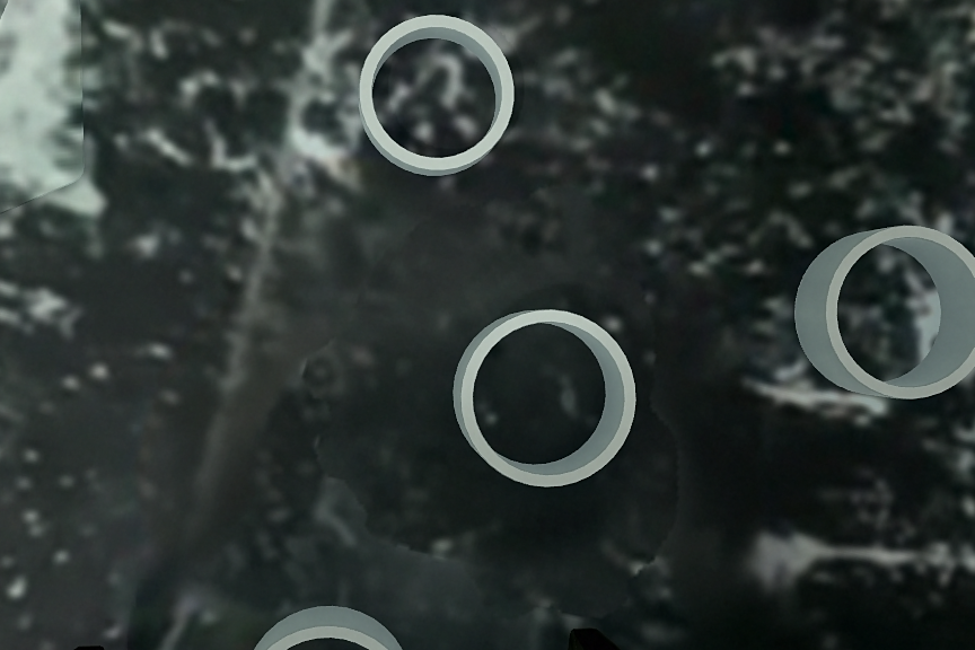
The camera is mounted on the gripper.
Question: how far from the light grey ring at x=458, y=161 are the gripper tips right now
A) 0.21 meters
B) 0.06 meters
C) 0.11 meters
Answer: B

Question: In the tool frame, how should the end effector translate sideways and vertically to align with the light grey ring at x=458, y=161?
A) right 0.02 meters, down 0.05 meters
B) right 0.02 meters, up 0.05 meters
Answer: B

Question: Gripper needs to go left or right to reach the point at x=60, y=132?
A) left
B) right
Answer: A

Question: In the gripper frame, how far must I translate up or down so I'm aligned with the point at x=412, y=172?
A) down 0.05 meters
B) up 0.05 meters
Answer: B

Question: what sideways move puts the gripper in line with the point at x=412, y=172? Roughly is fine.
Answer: right 0.01 meters

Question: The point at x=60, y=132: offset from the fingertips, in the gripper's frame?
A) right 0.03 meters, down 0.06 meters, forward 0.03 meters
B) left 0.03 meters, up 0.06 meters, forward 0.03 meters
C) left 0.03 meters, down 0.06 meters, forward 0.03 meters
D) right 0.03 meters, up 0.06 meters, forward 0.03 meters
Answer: B

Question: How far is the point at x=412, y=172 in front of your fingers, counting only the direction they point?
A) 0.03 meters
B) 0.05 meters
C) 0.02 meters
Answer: A

